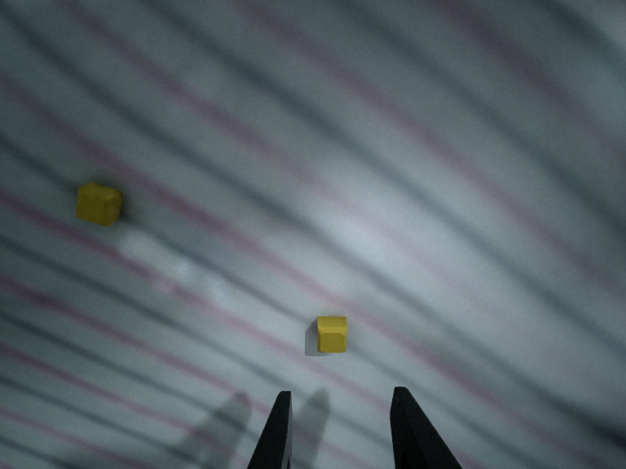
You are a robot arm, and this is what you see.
From where the picture was taken, the point at x=442, y=445 is about 8.2 cm away.
From where the picture was taken, the point at x=417, y=453 is about 8.2 cm away.
Between the point at x=251, y=466 and the point at x=116, y=194, the lens is nearest to the point at x=251, y=466.
The picture puts the point at x=282, y=401 at a depth of 10.1 cm.
The point at x=417, y=453 and the point at x=251, y=466 sit about 3.5 cm from each other.
Relative to the camera, the point at x=99, y=196 sits at a depth of 11.3 cm.
